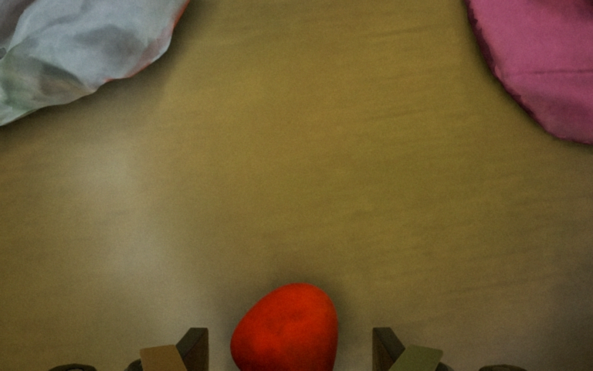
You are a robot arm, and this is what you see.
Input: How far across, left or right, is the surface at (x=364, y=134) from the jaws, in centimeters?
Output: 3.3 centimeters right.
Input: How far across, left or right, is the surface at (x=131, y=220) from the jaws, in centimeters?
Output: 7.2 centimeters left.
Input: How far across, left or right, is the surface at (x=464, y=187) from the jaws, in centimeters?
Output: 7.9 centimeters right.
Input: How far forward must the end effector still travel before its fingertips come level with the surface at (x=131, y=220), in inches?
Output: ~0.9 inches.
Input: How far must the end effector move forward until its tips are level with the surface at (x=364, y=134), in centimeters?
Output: ~2.3 centimeters.
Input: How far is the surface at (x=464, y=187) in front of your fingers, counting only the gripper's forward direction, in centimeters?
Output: ~2.3 centimeters.
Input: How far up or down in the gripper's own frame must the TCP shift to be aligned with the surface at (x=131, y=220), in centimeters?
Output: 5.0 centimeters up.
